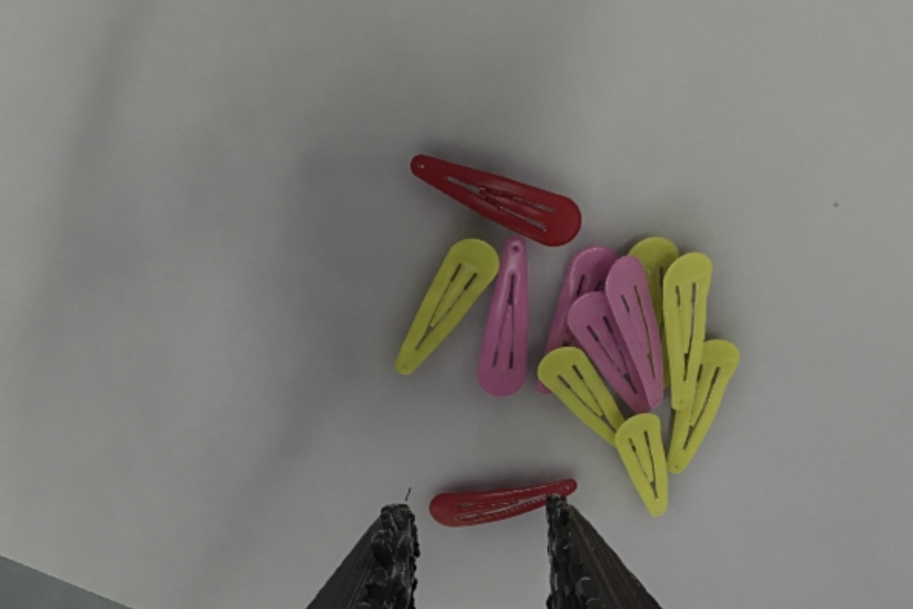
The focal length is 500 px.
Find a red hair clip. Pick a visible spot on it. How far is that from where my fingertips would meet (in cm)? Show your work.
Where the fingertips would meet: pixel (479, 530), depth ≈ 8.9 cm
Red hair clip: pixel (569, 211), depth ≈ 12.4 cm
Forward = object depth - fingertip depth = 12.4 - 8.9 = 3.5 cm
Right of the fingertips ≈ 2.3 cm
Down from the fingertips ≈ -5.9 cm
Distance = √(forward² + right² + down²) = √(3.5² + 2.3² + (-5.9)²) = 7.2 cm
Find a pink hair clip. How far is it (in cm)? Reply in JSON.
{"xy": [515, 265], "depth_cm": 12.7}
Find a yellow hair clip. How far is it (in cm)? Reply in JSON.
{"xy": [688, 275], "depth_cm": 12.2}
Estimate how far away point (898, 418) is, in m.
0.14
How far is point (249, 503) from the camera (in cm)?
15.5
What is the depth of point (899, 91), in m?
0.12
